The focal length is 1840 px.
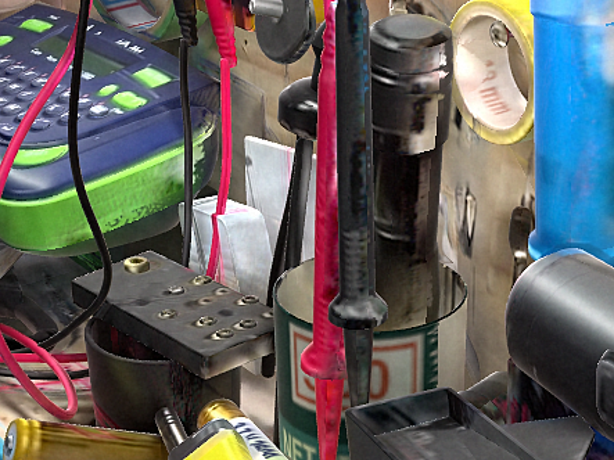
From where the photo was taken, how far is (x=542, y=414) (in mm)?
514

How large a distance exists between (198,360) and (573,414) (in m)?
0.13

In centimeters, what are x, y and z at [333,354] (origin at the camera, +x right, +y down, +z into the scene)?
(0.7, 3.4, 50.5)

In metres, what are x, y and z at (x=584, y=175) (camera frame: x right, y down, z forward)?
(0.076, -0.015, 0.504)

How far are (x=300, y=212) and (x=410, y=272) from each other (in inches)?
1.56

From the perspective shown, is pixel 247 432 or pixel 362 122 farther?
pixel 247 432

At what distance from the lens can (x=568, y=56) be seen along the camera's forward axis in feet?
1.62

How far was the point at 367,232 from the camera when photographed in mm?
481

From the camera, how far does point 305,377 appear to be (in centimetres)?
55.3

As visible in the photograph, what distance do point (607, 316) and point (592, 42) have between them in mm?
75

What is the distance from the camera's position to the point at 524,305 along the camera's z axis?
0.50 metres

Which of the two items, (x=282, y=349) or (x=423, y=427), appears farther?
(x=282, y=349)

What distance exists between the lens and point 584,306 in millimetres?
481

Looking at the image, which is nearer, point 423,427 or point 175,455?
point 423,427

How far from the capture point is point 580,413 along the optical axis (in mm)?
481

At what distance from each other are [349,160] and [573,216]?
0.07 metres

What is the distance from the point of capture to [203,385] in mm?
601

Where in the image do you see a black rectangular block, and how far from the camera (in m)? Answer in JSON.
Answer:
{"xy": [208, 333], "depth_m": 0.592}

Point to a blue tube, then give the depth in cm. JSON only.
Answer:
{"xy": [598, 39], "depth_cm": 48.9}
